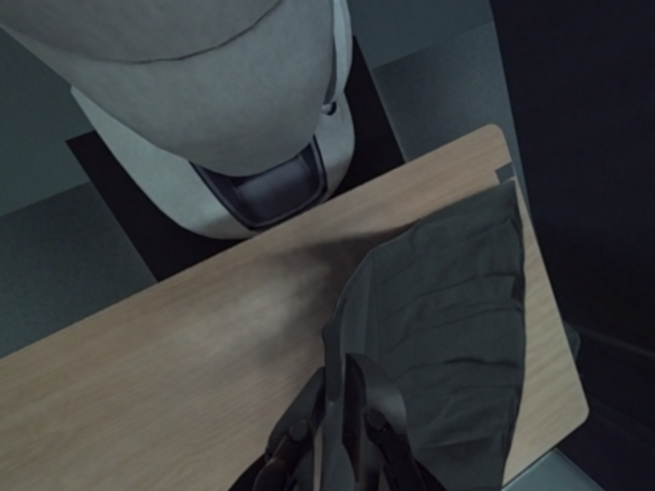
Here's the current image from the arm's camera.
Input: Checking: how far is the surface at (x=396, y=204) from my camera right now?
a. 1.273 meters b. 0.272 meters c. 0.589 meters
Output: b
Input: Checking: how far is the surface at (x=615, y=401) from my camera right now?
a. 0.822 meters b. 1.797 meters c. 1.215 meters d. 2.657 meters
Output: a
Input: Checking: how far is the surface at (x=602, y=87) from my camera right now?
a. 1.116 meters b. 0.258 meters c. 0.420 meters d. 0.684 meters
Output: d
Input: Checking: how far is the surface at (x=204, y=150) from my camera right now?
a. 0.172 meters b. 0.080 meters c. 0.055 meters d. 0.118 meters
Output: a
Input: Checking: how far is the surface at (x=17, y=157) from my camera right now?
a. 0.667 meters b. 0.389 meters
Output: a
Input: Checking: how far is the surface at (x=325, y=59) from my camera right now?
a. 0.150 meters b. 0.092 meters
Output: a
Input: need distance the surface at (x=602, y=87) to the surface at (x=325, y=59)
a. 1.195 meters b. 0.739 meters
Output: a
